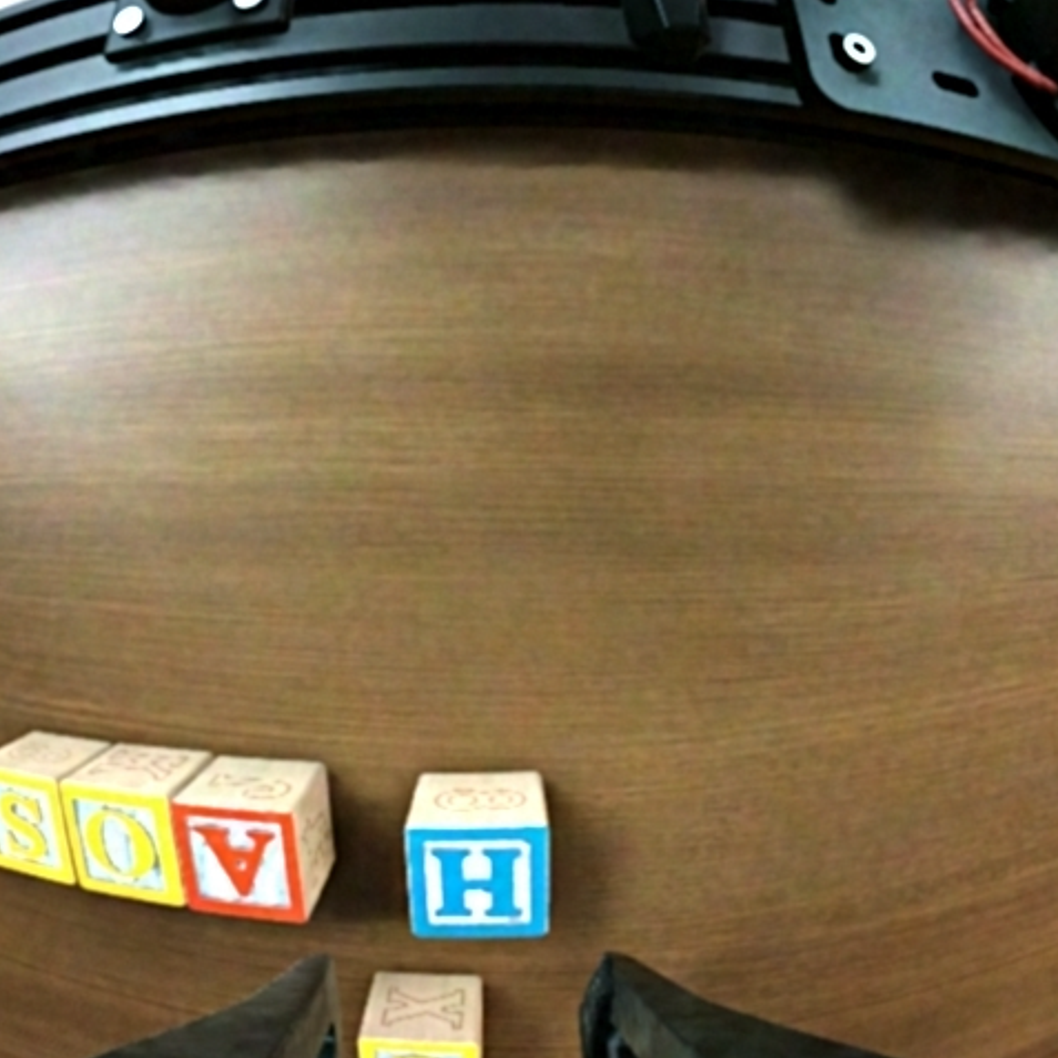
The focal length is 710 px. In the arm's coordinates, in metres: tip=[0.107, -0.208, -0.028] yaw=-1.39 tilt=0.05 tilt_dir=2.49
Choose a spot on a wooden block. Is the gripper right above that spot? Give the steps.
Wooden block: at (143, 835)
Where the gripper would land: (468, 893)
Offset right in the picture ≈ -0.075 m
Offset up in the picture ≈ 0.009 m
Picture right, in the arm's axes = (cos(yaw), sin(yaw)) = (cos(-1.39), sin(-1.39)) = (0.180, -0.984)
Picture up, in the arm's axes = (-sin(yaw), cos(yaw)) = (0.984, 0.180)
Move = offset right × picture right + offset up × picture up = -0.075 × (0.180, -0.984) + 0.009 × (0.984, 0.180) = (-0.005, 0.075) m
New position = tip + move = (0.107, -0.208) + (-0.005, 0.075) = (0.102, -0.133) m
Distance to move = √((-0.005)² + 0.075²) = 0.075 m
Lined up (within 0.02 m)? 0.075 ≥ 0.02, so no
